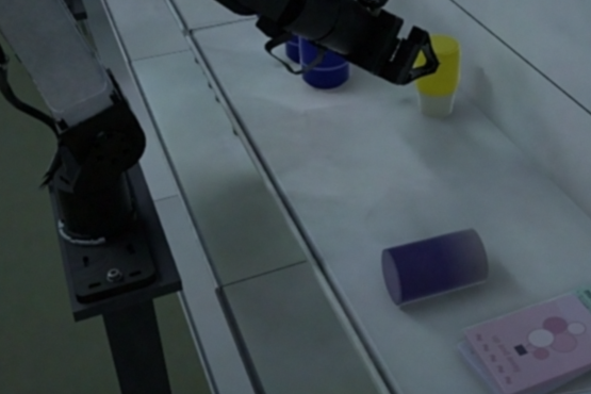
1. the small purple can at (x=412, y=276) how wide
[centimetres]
Around 5.1cm, I'd say.
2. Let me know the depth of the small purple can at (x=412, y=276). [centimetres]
I'd estimate 74.6cm.
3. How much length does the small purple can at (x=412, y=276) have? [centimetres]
9.6cm end to end.
